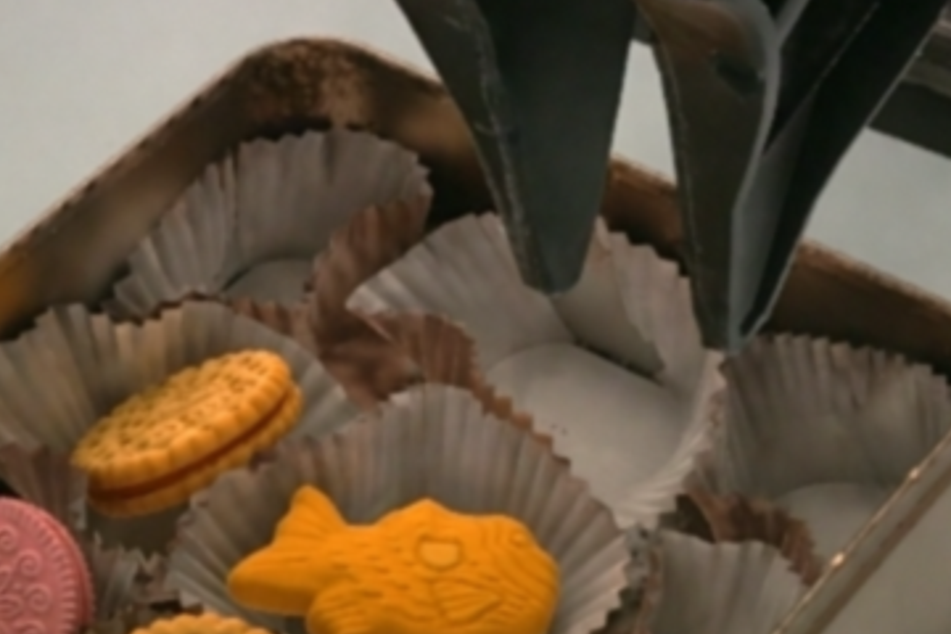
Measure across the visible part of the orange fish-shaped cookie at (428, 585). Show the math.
Physical size ≈ 6.2 cm
Endpoints: (240, 564), (556, 600)
Apparent size = √((556 - 240)² + (600 - 564)²) = 318 px
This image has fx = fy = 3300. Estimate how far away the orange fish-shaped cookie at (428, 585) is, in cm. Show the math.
Distance from the camera = focal length × physical size / apparent size = 3300 × 6.2 / 318 = 64.3 cm
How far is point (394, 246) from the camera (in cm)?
71.0
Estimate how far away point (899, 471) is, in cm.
67.8
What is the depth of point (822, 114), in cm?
51.0
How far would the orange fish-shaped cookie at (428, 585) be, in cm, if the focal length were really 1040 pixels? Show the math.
Distance from the camera = focal length × physical size / apparent size = 1040 × 6.2 / 318 = 20.3 cm
